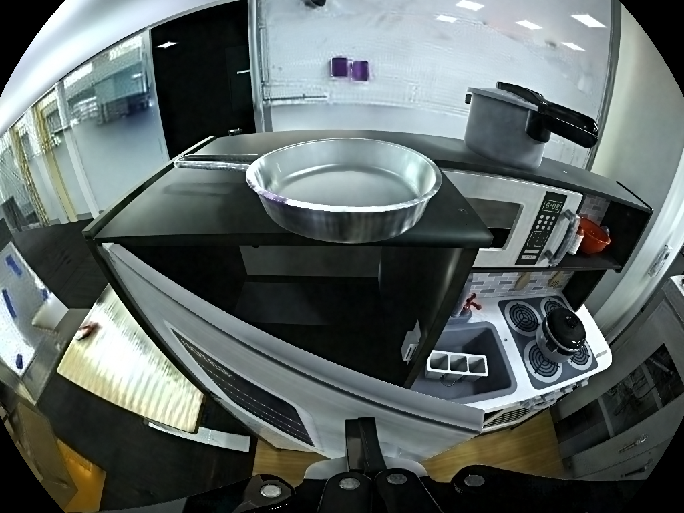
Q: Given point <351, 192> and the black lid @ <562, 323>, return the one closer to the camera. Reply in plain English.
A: Between point <351, 192> and the black lid @ <562, 323>, the one closer to the camera is point <351, 192>.
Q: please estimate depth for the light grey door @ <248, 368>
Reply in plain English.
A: Relative to the camera, the light grey door @ <248, 368> sits at a depth of 11.8 cm.
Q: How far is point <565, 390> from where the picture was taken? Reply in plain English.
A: In camera coordinates, point <565, 390> has a depth of 40.2 cm.
